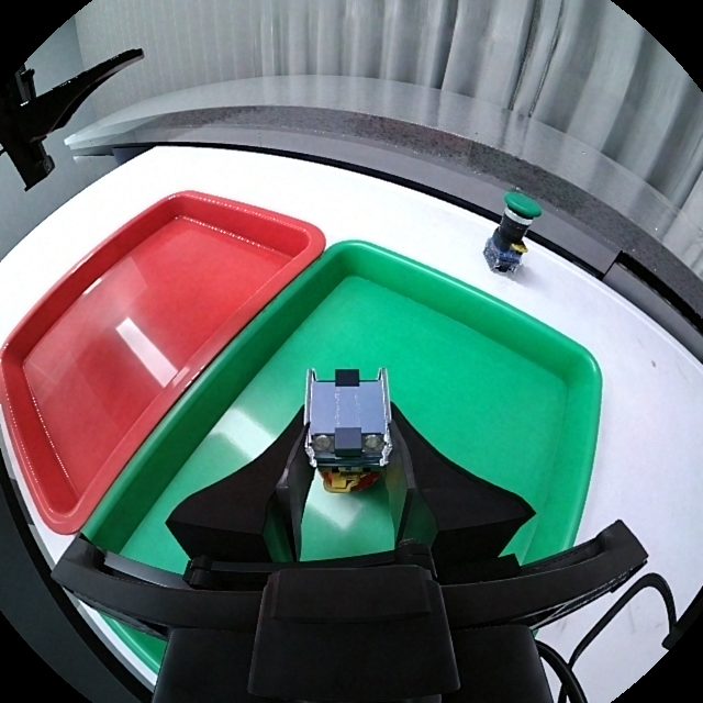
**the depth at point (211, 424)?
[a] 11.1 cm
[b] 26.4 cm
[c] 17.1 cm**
c

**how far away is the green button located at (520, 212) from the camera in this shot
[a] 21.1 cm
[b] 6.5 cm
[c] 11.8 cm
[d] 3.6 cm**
a

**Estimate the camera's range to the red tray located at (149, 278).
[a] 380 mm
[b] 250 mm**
b

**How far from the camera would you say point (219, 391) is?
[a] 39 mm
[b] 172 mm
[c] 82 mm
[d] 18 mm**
b

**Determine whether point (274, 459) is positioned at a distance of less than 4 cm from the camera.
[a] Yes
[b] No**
b

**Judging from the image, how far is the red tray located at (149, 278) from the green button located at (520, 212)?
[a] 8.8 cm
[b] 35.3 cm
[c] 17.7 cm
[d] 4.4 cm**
b

